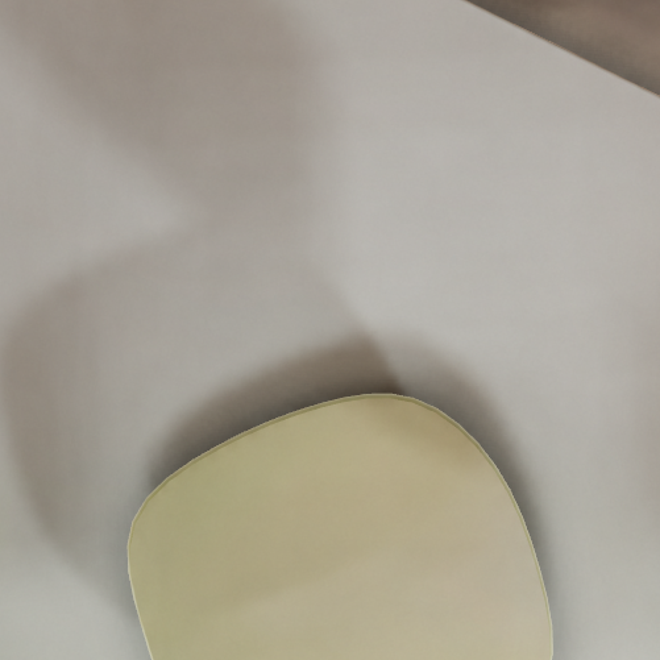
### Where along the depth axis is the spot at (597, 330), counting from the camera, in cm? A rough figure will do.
About 24 cm.

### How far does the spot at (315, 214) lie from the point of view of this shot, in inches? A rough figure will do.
I'd say 9 in.

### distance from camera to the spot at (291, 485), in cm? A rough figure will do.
22 cm or so.

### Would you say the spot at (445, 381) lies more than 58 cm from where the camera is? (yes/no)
no

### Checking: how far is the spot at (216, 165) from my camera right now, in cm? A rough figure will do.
It's 24 cm away.

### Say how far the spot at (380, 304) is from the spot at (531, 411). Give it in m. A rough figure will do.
About 0.03 m apart.

